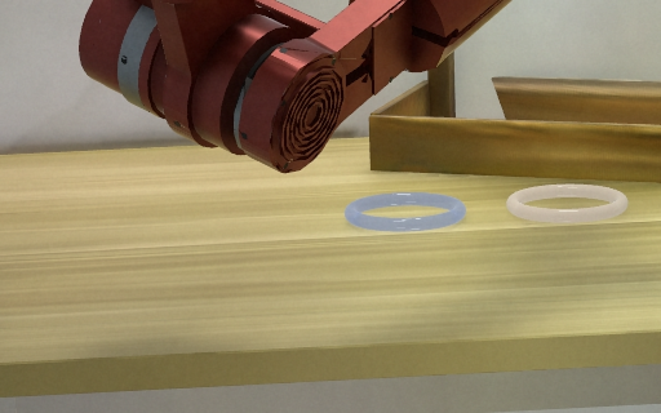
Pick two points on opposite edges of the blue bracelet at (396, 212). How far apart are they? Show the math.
Physical size ≈ 7.2 cm
Edges: (345, 212), (466, 212)
Size in the image = 466 − 345 = 121 px
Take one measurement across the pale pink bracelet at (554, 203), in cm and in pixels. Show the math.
Physical size ≈ 7.2 cm
Edges: (506, 203), (627, 203)
Size in the image = 627 − 506 = 121 px
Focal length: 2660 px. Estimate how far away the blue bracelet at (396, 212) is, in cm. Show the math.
Depth = focal length × physical size ÷ size in the image = 2660 × 7.2 ÷ 121 = 158.3 cm
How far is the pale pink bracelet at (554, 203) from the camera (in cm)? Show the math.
Depth = focal length × physical size ÷ size in the image = 2660 × 7.2 ÷ 121 = 158.3 cm
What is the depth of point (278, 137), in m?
1.25
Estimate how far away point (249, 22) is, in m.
1.27
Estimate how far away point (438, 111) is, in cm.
181.3
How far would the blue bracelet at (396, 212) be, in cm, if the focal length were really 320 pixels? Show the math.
Depth = focal length × physical size ÷ size in the image = 320 × 7.2 ÷ 121 = 19.0 cm
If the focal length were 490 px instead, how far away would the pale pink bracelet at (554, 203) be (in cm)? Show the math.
Depth = focal length × physical size ÷ size in the image = 490 × 7.2 ÷ 121 = 29.2 cm
